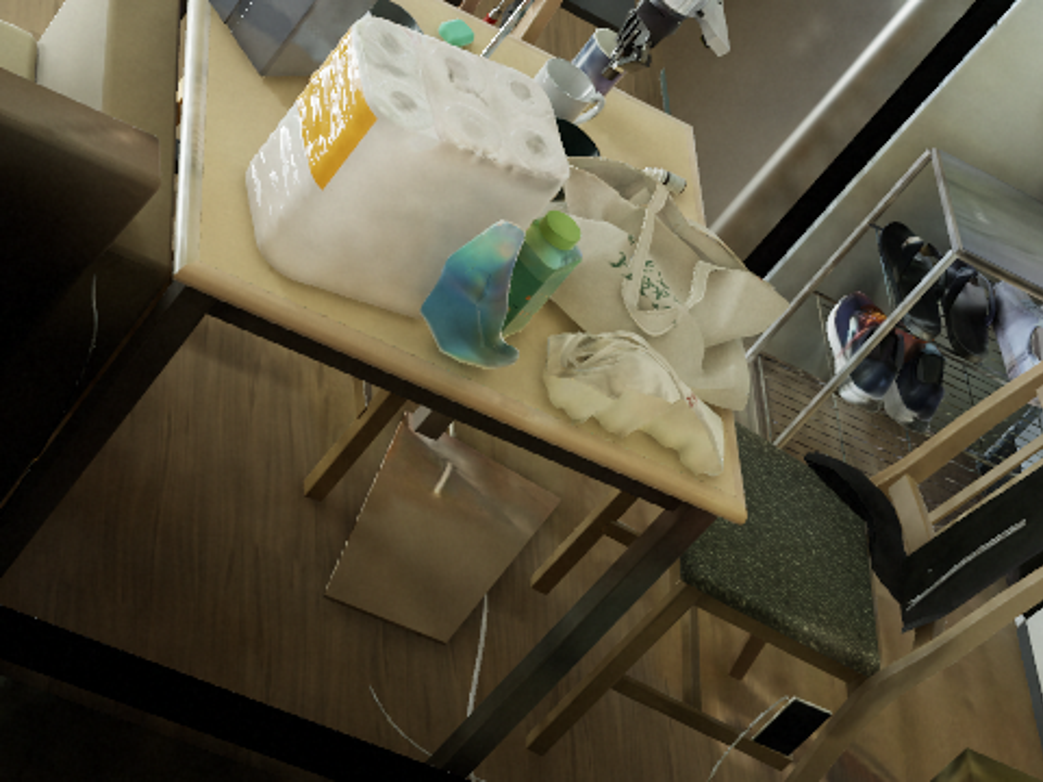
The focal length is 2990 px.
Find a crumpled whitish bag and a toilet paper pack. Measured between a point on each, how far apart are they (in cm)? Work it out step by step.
Crumpled whitish bag: pixel (618, 368), depth ≈ 408.3 cm
Toilet paper pack: pixel (426, 127), depth ≈ 381.4 cm
Gap across the image ≈ 38.7 cm
Depth gap = 408.3 - 381.4 = 26.9 cm
Total distance = sqrt(gap across the image^2 + depth gap^2) = sqrt(38.7^2 + 26.9^2) = 47.1 cm
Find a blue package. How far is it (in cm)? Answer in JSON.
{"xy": [468, 303], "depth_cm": 394.8}
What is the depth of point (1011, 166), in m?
5.79
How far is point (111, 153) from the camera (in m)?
3.75
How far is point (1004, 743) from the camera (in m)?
5.67
